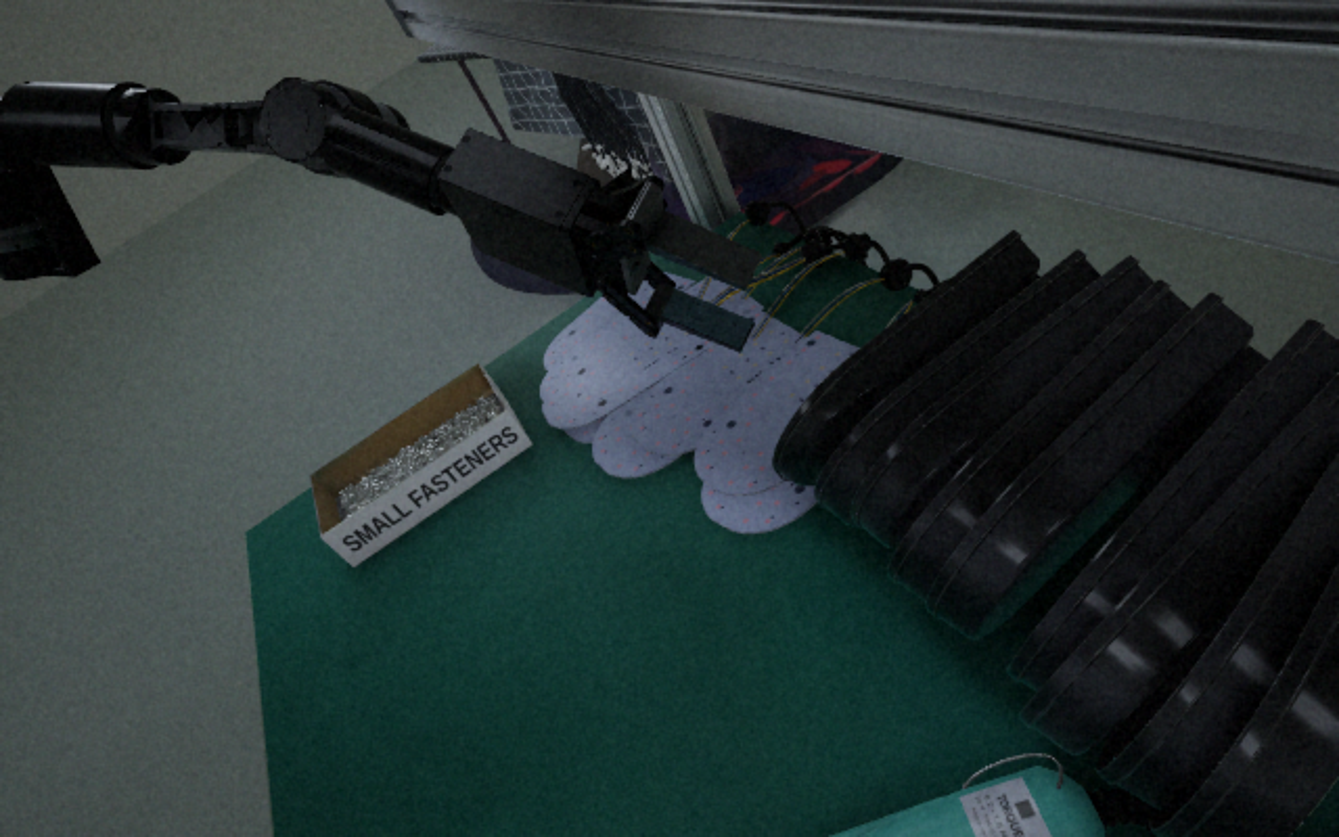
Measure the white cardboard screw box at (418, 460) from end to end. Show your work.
True size ≈ 19.0 cm
Edge pixels: (320, 529), (505, 401)
Apparent size = √((505 - 320)² + (529 - 401)²) = 225 px
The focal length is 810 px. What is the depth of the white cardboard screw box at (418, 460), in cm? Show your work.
Depth = focal length × true size / apparent size = 810 × 19.0 / 225 = 68.4 cm
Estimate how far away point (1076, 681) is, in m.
0.296
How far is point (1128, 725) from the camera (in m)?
0.354
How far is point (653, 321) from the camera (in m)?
0.566
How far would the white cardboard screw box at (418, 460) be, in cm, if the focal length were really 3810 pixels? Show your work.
Depth = focal length × true size / apparent size = 3810 × 19.0 / 225 = 321.7 cm
